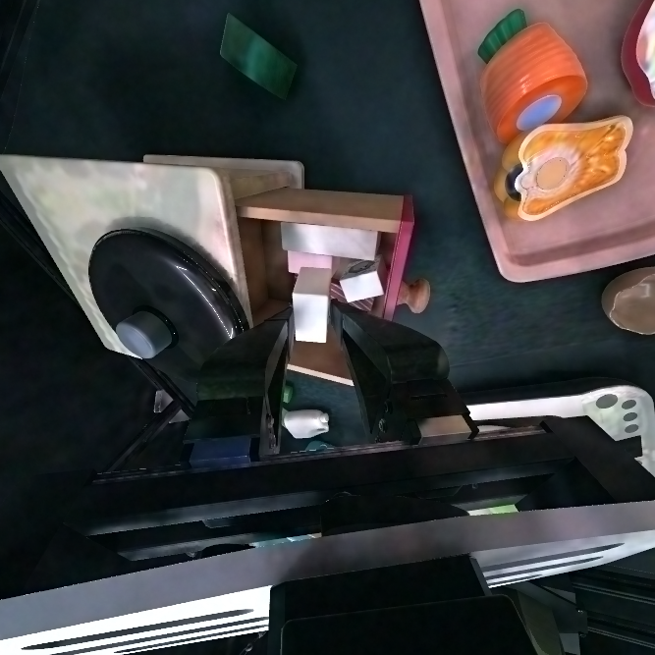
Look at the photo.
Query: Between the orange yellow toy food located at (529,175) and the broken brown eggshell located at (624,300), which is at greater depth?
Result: The broken brown eggshell.
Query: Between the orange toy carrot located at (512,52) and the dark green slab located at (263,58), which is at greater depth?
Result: The dark green slab.
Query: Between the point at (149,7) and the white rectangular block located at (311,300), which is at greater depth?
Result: The point at (149,7).
